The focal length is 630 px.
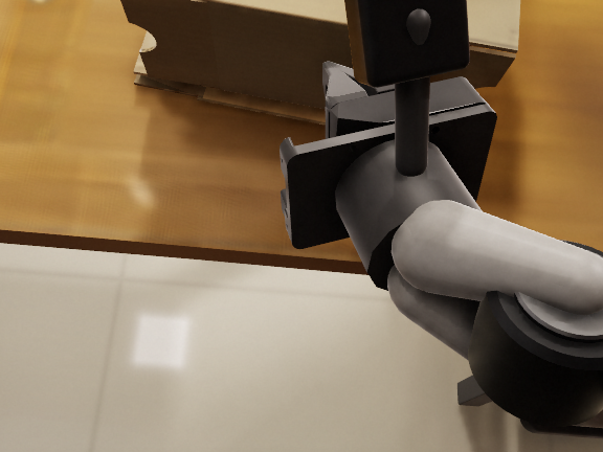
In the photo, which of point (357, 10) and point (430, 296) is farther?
point (430, 296)

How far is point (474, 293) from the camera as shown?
0.241 metres

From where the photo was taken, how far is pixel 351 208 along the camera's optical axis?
11.18 inches

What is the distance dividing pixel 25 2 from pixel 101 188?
18.0 cm

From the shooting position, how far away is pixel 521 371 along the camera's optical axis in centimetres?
22.9

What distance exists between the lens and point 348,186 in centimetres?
28.8

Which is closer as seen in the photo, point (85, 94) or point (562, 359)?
point (562, 359)

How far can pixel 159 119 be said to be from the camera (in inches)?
17.79

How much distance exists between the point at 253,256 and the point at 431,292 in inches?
7.37

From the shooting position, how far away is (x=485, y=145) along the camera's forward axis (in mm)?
307

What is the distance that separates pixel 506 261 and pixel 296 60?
215 millimetres

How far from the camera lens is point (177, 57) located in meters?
0.413

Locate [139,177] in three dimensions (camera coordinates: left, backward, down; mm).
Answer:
(113, -433, -34)

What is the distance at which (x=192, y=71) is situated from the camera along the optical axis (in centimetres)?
42.8

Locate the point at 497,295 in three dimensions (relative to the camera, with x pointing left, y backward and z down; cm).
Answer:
(-7.2, -23.1, 2.5)

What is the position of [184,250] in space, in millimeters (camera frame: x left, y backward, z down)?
(80, -423, 17)

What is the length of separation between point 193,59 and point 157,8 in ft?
0.172

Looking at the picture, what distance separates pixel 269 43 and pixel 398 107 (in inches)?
6.00

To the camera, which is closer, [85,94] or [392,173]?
[392,173]

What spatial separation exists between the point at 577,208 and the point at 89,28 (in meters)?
0.386

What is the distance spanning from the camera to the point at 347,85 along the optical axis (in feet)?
1.034

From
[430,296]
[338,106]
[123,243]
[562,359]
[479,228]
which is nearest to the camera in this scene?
[562,359]

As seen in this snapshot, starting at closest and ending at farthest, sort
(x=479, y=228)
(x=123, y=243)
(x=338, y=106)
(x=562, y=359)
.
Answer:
1. (x=562, y=359)
2. (x=479, y=228)
3. (x=338, y=106)
4. (x=123, y=243)
